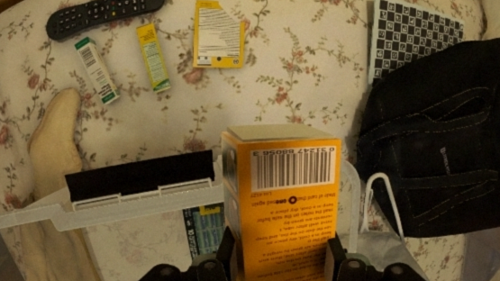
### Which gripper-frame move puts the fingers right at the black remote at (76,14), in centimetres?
29.8 to the left, 22.7 up, 20.4 forward

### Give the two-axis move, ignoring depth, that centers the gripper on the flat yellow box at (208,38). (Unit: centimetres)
10.6 to the left, 17.1 up

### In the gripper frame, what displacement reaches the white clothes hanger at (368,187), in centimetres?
17.8 to the right, 9.4 down, 35.1 forward

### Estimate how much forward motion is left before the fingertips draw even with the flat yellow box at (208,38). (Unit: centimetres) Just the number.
28.5

